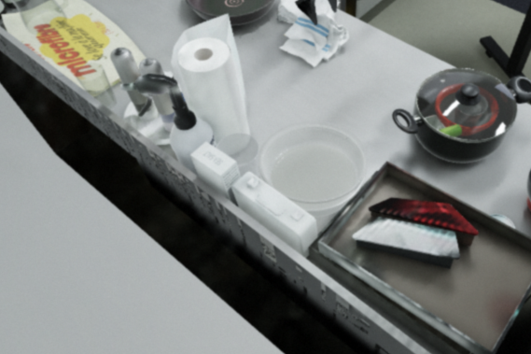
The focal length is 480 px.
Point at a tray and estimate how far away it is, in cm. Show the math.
Position in the image: (478, 293)
Edge pixels: (355, 198), (521, 306)
Apparent span = √((521 - 355)² + (306 - 198)²) = 198 px
Real span ≈ 41.0 cm
Distance from the camera = focal length · real span / apparent span = 480 · 41.0 / 198 = 99.4 cm
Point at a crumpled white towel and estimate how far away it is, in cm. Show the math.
Position in the image: (315, 39)
Edge pixels: (300, 57), (331, 17)
Apparent span = √((331 - 300)² + (57 - 17)²) = 51 px
Real span ≈ 14.5 cm
Distance from the camera = focal length · real span / apparent span = 480 · 14.5 / 51 = 136.5 cm
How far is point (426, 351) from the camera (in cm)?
85.9
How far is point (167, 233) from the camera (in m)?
2.177
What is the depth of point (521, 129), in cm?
127.4
